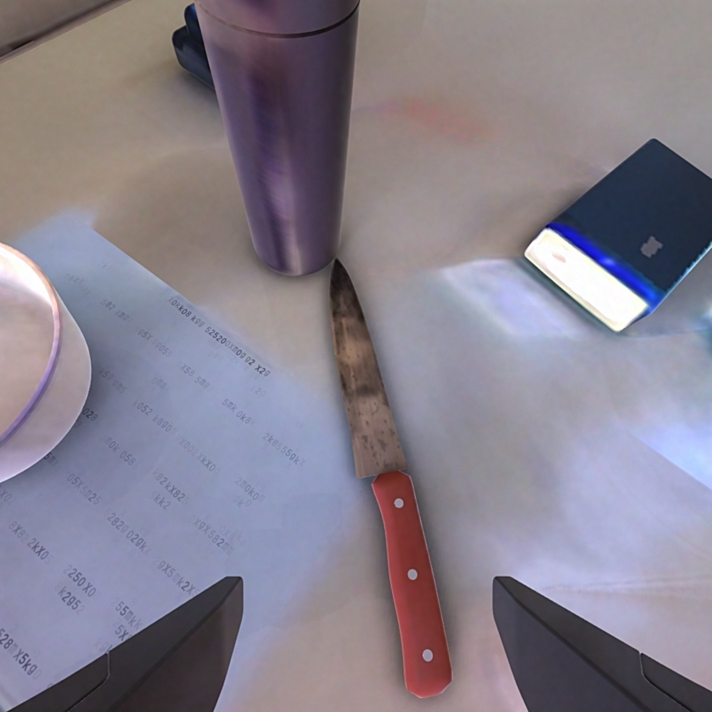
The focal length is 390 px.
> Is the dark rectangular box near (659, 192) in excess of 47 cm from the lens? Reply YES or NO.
NO.
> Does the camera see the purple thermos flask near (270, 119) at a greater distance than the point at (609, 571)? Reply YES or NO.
NO.
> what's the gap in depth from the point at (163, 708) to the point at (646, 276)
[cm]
19.8 cm.
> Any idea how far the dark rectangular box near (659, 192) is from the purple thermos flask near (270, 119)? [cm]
29.5 cm.
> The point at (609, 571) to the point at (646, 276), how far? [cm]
18.9 cm.
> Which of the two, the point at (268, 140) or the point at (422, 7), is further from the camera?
The point at (422, 7).
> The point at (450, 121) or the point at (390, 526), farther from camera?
The point at (450, 121).
